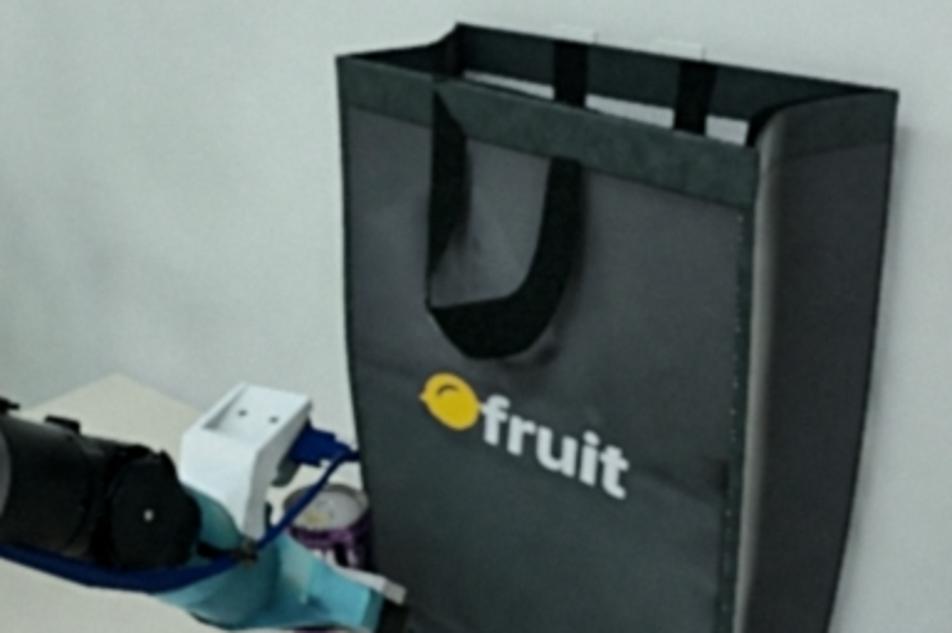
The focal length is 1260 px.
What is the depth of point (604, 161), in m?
0.60
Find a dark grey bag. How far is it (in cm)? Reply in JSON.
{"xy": [636, 369], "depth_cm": 64.8}
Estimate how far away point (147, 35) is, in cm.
102.7
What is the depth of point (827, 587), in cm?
75.8
